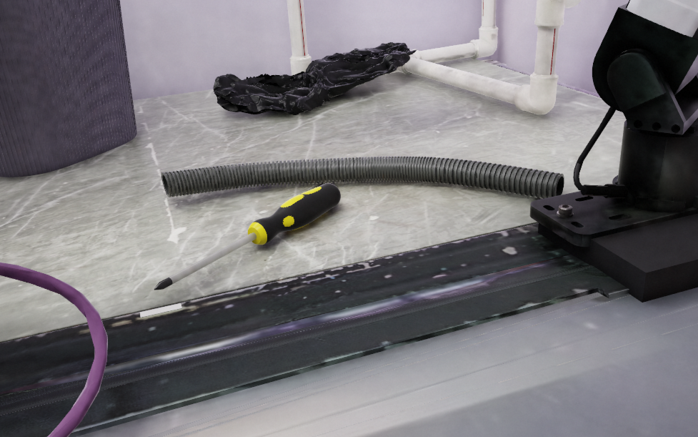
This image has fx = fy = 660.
**Question:** Given the black bag at column 249, row 91 and the dark grey ribbed tube at column 272, row 171, return the one closer to the camera.
**Answer:** The dark grey ribbed tube

**Question:** Determine the distance from the dark grey ribbed tube at column 272, row 171 to point column 146, row 3.
**Answer:** 0.543 m

**Question:** Let me know the depth of point column 581, row 97.
**Answer:** 0.925 m

